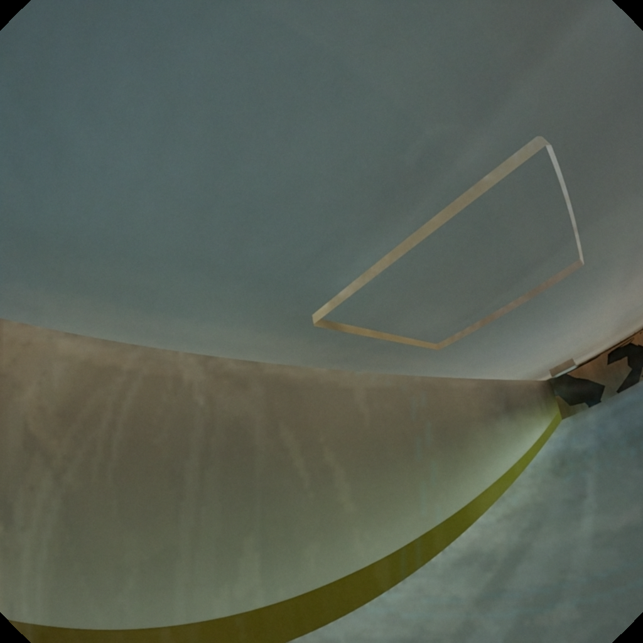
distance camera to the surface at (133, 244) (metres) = 0.077
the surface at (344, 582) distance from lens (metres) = 0.133
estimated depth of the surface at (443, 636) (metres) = 0.075
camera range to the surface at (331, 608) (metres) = 0.119
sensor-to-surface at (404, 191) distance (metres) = 0.079
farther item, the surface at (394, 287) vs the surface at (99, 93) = surface at (394, 287)
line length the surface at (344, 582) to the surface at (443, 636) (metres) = 0.073
